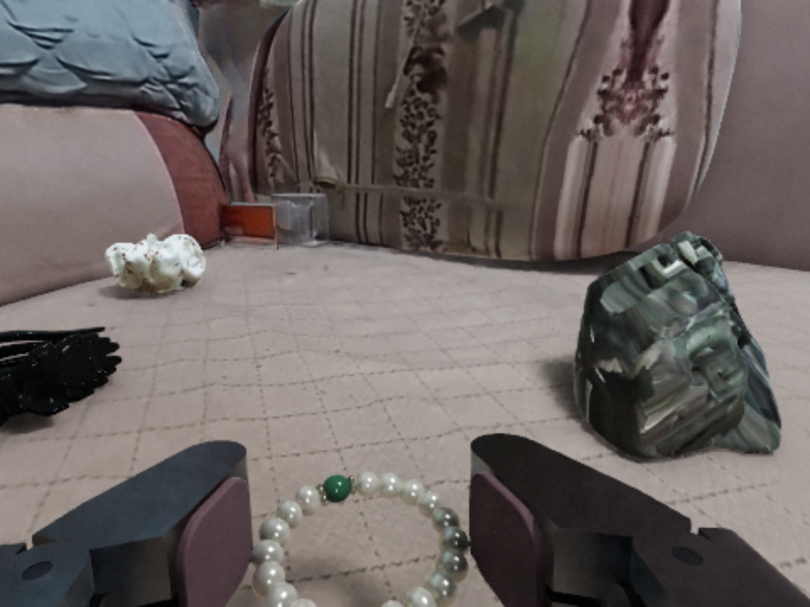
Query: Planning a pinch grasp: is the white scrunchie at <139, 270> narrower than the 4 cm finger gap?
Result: no
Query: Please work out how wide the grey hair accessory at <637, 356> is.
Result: 10 cm
